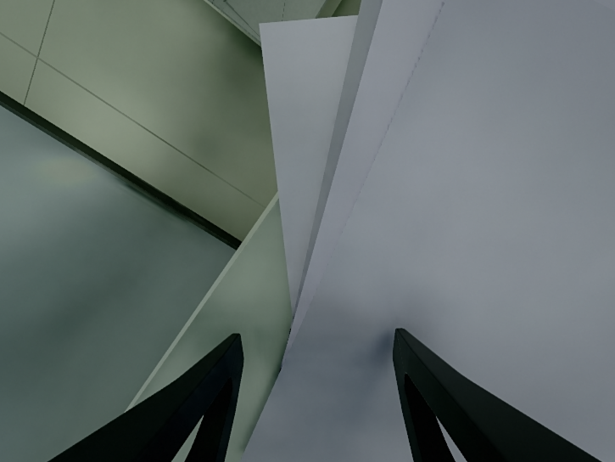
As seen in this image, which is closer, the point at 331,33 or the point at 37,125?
the point at 331,33

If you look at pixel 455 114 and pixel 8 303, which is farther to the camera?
pixel 8 303

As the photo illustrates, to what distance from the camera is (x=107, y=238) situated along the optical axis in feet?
2.105

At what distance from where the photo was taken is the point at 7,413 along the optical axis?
350 mm

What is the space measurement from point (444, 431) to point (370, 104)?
0.142 meters

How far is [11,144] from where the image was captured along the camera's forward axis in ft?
2.239

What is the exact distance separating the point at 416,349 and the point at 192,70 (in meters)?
0.866

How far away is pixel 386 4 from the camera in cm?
7.2

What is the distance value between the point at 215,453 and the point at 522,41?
0.450ft

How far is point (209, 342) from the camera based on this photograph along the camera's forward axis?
124 millimetres

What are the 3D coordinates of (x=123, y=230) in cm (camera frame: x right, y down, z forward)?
(-42.2, -0.1, 68.7)

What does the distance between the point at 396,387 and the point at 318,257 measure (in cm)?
6.8

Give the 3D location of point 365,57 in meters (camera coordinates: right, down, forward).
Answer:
(0.015, -0.046, 0.078)

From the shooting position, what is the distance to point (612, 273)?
98 millimetres

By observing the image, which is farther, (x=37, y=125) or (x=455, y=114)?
(x=37, y=125)

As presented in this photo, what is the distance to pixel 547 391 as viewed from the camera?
0.121 metres

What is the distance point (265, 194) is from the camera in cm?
88.3

